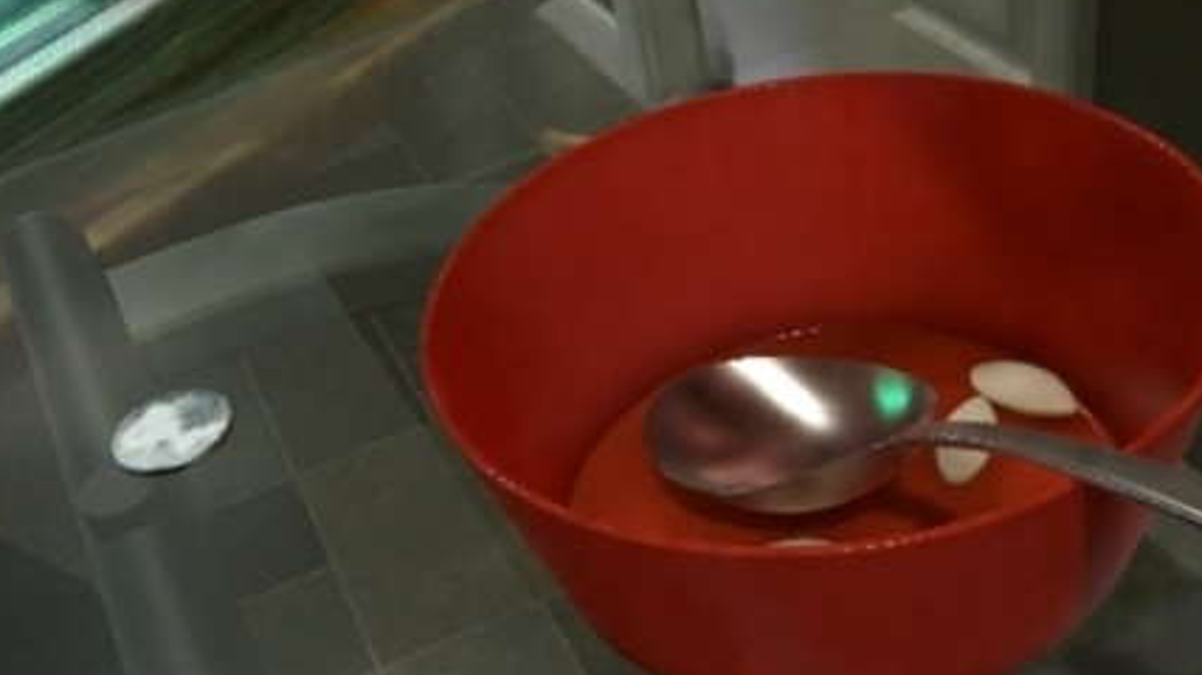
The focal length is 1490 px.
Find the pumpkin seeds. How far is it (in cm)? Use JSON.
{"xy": [1037, 395], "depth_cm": 25.3}
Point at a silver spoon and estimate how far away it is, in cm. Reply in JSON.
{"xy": [730, 437], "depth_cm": 26.4}
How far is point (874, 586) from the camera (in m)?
0.18
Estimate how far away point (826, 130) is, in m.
0.27
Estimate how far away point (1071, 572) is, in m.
0.20
